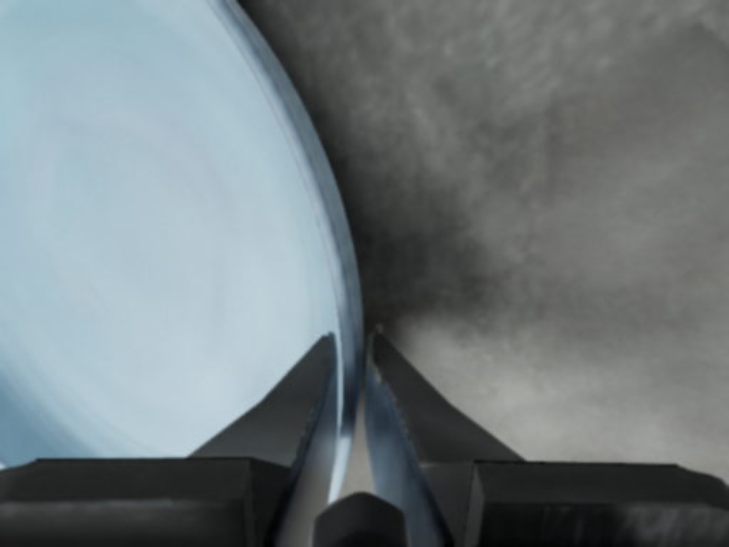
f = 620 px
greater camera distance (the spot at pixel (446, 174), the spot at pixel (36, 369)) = The spot at pixel (36, 369)
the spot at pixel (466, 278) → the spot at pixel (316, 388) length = 4.4 cm
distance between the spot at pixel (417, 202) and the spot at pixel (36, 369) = 17.2 cm
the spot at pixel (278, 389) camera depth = 10.3 cm
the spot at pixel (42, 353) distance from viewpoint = 22.5 cm
